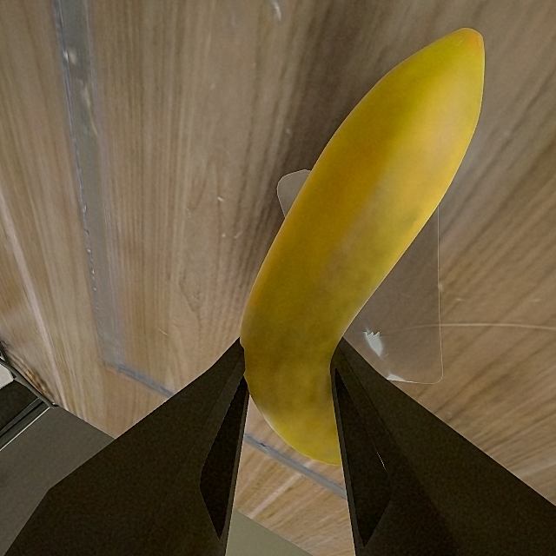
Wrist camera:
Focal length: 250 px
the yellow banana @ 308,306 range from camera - 6.6 centimeters
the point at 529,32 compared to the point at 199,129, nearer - The point at 529,32
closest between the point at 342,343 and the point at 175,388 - The point at 342,343
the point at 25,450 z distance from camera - 121.9 centimeters
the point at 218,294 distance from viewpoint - 18.1 centimeters
